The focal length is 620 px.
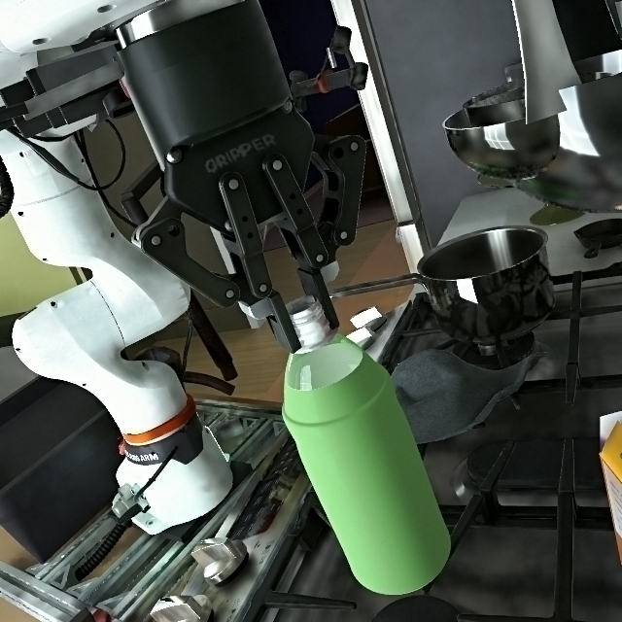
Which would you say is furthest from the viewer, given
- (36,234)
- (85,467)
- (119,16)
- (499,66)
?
(499,66)

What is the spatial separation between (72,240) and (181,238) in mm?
543

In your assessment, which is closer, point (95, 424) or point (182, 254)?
point (182, 254)

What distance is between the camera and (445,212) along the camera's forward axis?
1.672 m

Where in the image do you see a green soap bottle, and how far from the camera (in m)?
(377, 462), 0.355 m

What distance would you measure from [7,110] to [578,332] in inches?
27.10

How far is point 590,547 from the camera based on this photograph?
567 mm

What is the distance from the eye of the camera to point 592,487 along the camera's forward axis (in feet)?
2.003

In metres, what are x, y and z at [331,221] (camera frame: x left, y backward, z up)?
(-0.012, -0.360, 0.053)

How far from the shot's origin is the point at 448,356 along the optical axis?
27.74 inches

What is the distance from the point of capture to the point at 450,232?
1.409 m

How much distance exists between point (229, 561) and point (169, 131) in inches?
18.30

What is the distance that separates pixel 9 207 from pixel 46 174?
0.345m

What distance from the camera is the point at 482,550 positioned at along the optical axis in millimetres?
605

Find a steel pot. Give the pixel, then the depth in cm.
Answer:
(462, 280), 76.5 cm

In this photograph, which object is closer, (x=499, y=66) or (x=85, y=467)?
(x=85, y=467)

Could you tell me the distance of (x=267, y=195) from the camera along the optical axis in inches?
12.58

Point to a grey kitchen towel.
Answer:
(435,414)

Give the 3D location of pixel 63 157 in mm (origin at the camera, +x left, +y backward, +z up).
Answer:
(302, -753, 187)

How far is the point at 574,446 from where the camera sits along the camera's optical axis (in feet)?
2.149

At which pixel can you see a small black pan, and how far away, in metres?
(612, 231), 1.104 metres
